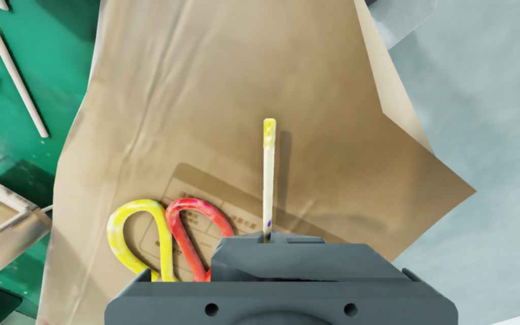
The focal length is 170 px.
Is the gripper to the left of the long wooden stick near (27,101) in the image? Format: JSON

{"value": false}

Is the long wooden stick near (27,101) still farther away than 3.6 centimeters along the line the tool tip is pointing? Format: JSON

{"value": false}

